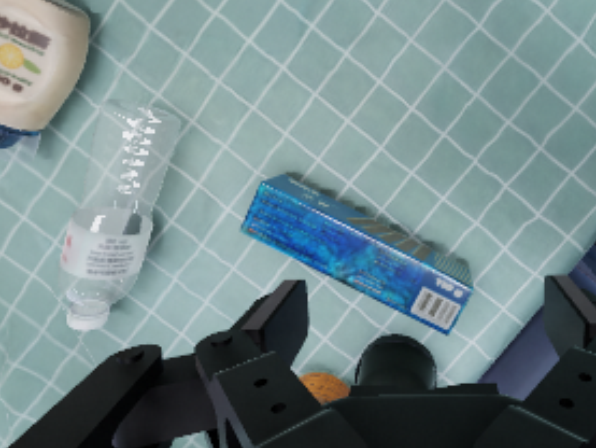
(1) Between the blue box seen at (448, 285) and the beige salad dressing bottle seen at (29, 24), what's closest to the camera?
Solution: The blue box.
(2) Between pixel (136, 382) and the clear plastic water bottle seen at (95, 244), what's closest to the camera?
Solution: Pixel (136, 382).
(3) Between pixel (571, 70) and pixel (575, 365), what's closest to the camera?
Solution: Pixel (575, 365).
(4) From this vantage point, how far off is pixel (315, 158)?
Solution: 396 millimetres.
(5) What's the z-distance of pixel (349, 44) from the camera?
Solution: 356 millimetres.
(6) Estimate depth: pixel (437, 257).
Solution: 362 millimetres.
